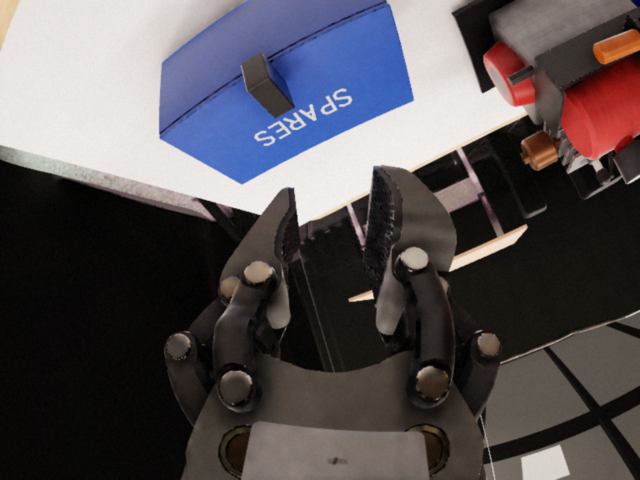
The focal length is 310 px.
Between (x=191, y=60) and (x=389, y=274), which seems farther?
(x=191, y=60)

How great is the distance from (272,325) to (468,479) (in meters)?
0.078

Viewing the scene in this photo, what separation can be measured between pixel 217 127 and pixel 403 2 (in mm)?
171

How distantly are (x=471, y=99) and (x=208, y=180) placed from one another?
13.14 inches

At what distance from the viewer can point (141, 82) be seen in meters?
0.184

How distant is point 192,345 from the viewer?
0.261 ft

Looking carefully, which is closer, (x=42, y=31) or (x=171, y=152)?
(x=42, y=31)

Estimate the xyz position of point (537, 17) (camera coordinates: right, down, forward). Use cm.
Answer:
(17.9, -18.3, 16.0)

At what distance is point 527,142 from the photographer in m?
0.239

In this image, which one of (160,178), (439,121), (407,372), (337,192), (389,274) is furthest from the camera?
(337,192)

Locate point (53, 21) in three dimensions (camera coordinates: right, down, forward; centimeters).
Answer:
(-16.5, -13.5, 10.4)

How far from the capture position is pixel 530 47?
0.550 feet

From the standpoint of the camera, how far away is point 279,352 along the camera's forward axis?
3.91 inches

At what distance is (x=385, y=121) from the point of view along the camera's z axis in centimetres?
33.1

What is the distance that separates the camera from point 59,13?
0.336 feet

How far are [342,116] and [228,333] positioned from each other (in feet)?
0.524

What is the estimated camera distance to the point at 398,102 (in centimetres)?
18.5
